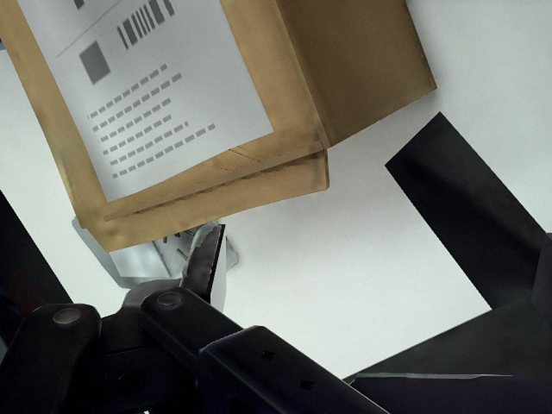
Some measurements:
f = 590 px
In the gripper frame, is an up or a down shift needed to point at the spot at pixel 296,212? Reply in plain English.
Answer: For pointing at the spot at pixel 296,212, the required vertical shift in the gripper's own frame is down.
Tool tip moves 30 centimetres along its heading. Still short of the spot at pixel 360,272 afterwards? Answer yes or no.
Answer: no
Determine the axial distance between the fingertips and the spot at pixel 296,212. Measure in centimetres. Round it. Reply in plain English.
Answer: The approach-axis offset between the TCP and the spot at pixel 296,212 is 25 centimetres.
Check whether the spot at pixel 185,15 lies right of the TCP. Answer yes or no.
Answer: no
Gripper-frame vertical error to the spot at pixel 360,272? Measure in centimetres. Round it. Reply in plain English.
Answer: The TCP, moving up or down in the tool frame to center on the spot at pixel 360,272, needs to go 13 centimetres down.
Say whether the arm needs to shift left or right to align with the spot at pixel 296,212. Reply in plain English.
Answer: The side of the gripper that the spot at pixel 296,212 is on is the left.
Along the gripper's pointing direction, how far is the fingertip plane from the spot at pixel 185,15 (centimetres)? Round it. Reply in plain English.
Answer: The spot at pixel 185,15 lies ahead of the gripper tips, along the gripper axis, by 13 centimetres.
